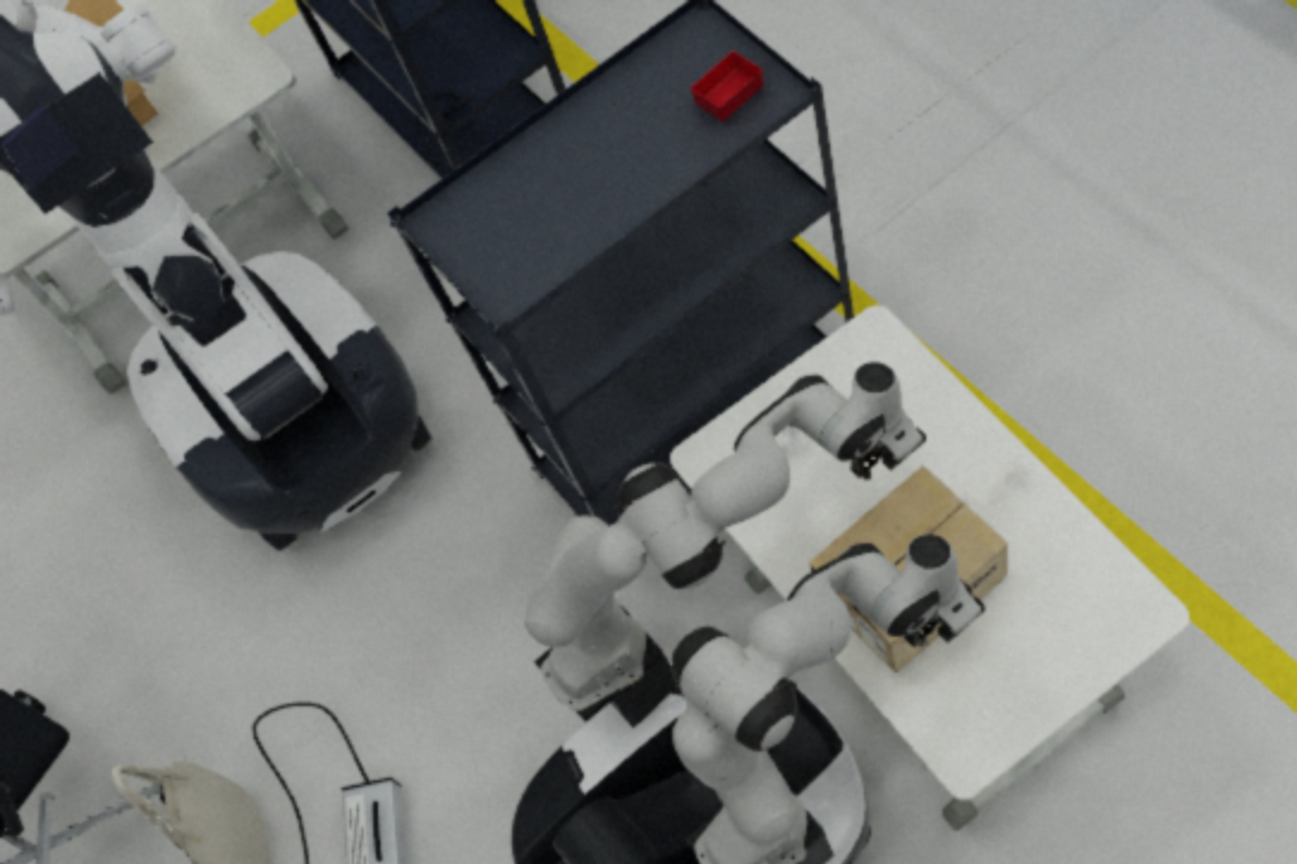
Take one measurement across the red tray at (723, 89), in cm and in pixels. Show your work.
Real size ~ 14.0 cm
Opposite edges: (703, 107), (753, 63)
Size in pixels = sqrt((753 - 703)**2 + (107 - 63)**2) = 67 px
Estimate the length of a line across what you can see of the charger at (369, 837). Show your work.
Real size ~ 13.8 cm
Opposite edges: (344, 839), (403, 835)
Size in pixels = sqrt((403 - 344)**2 + (839 - 835)**2) = 59 px
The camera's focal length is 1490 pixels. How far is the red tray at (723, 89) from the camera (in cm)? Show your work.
Depth = focal length * real size / size in pixels = 1490 * 14.0 / 67 = 311.3 cm
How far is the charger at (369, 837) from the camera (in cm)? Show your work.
Depth = focal length * real size / size in pixels = 1490 * 13.8 / 59 = 348.5 cm
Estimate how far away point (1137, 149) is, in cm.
409.2
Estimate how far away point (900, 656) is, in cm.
288.6
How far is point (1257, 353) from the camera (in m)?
3.79
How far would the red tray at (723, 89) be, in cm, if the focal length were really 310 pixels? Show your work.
Depth = focal length * real size / size in pixels = 310 * 14.0 / 67 = 64.8 cm
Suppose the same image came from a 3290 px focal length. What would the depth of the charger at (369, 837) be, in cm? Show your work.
Depth = focal length * real size / size in pixels = 3290 * 13.8 / 59 = 769.5 cm
